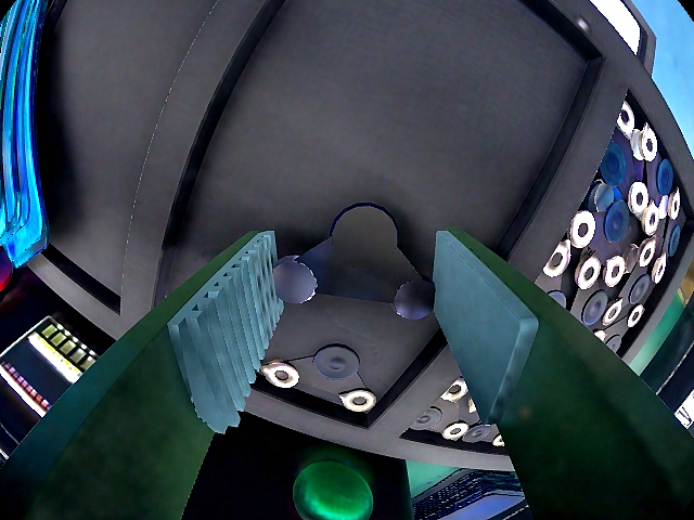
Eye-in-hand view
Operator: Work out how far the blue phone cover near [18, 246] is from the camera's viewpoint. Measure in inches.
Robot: approx. 2.7 inches
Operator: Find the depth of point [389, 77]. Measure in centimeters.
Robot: approx. 7.1 centimeters
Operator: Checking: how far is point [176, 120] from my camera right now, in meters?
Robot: approx. 0.067 meters
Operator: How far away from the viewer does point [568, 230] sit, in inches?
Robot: approx. 3.2 inches
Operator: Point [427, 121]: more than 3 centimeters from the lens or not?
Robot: yes
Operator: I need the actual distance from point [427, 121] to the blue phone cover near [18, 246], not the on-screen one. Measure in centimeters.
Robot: approx. 17.5 centimeters
